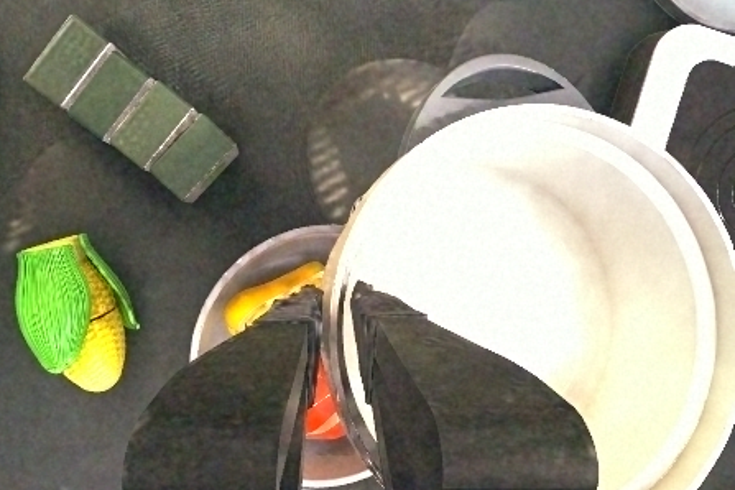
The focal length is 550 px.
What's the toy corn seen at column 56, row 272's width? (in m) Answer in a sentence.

Edge to edge, the toy corn seen at column 56, row 272 spans 0.032m.

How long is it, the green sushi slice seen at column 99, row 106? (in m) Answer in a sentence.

In real life, the green sushi slice seen at column 99, row 106 is about 0.036m long.

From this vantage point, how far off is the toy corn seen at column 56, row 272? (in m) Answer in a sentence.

The estimated depth of the toy corn seen at column 56, row 272 from the camera is 0.249m.

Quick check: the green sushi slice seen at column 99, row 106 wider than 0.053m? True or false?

false

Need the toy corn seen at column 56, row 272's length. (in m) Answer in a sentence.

The actual length of the toy corn seen at column 56, row 272 is close to 0.055m.

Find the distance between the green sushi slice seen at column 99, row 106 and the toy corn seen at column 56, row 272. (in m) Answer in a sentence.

Measured point to point, the green sushi slice seen at column 99, row 106 and the toy corn seen at column 56, row 272 are 0.078m apart.

